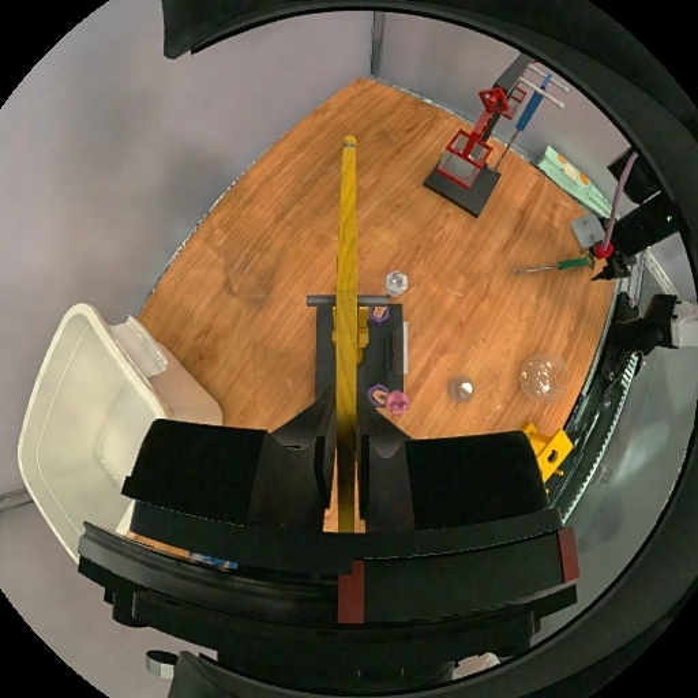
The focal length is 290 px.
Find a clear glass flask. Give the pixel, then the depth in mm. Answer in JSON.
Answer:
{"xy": [550, 375], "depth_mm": 340}

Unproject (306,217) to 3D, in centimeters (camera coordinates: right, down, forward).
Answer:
(-6.9, -21.0, 43.0)

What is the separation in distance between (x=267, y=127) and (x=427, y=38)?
408 millimetres

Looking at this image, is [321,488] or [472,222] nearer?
[321,488]

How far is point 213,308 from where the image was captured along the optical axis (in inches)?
16.39

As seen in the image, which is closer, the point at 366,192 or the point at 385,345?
the point at 385,345

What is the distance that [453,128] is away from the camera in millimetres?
453

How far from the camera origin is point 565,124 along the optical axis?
356mm

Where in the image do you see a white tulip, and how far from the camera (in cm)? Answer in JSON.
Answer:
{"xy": [391, 282], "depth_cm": 25.0}

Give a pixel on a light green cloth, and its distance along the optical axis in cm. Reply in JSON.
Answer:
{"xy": [559, 177], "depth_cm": 43.5}

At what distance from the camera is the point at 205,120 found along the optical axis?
29.6 centimetres

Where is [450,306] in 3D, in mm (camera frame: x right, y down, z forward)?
(151, -64, 414)

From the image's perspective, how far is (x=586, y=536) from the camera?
0.363 m

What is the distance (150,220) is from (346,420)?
0.436m

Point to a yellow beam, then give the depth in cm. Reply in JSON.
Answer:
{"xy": [348, 355], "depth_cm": 11.3}

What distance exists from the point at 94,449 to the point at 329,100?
0.849 meters

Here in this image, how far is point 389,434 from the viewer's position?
90mm

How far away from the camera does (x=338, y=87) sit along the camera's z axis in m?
0.469

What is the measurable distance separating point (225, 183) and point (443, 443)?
558 millimetres

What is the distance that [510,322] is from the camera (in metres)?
0.410

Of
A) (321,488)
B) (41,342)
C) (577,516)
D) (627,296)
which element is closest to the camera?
(321,488)
